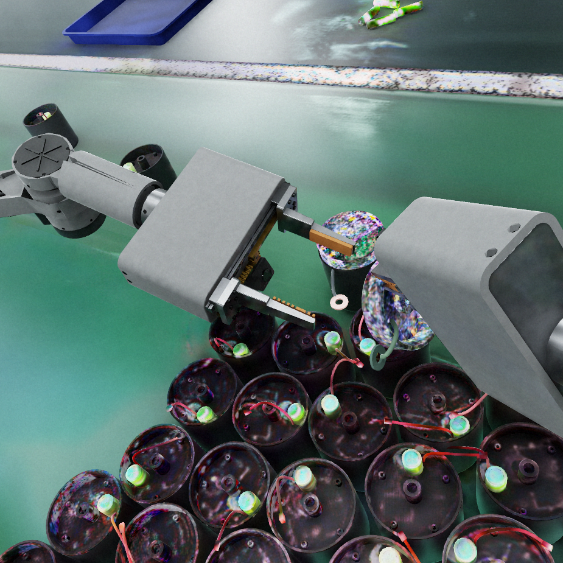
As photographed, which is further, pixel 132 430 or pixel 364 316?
pixel 132 430

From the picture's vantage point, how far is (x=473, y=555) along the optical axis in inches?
15.08

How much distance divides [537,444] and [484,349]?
0.220m

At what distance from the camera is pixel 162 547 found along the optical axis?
444 millimetres

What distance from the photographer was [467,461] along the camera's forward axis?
0.481 metres

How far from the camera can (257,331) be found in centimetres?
58.3

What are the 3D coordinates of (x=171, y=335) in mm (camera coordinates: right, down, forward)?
(-145, 71, 700)

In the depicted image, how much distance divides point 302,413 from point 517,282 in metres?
0.305

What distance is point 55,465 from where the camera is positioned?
2.035ft

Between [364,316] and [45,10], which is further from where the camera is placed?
[45,10]

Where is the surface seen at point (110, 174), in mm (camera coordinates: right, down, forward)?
(-150, -94, 464)

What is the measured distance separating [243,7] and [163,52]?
9.29 inches

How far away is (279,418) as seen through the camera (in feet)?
1.670

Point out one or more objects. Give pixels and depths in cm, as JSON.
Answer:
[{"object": "conveyor side rail", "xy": [477, 81], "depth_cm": 86.0}, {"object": "black case", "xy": [310, 515], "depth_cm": 44.3}]

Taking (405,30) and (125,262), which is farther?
(405,30)

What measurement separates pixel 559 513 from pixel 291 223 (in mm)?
303

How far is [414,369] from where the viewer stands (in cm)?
48.7

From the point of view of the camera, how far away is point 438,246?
24.6cm
